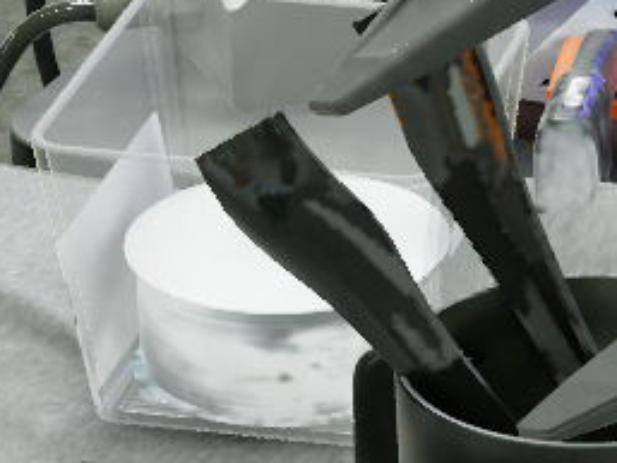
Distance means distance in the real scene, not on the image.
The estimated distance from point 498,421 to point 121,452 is 0.2 m.
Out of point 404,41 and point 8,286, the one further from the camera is point 8,286.
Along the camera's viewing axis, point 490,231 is 1.3 m out.
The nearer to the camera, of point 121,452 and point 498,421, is point 498,421.
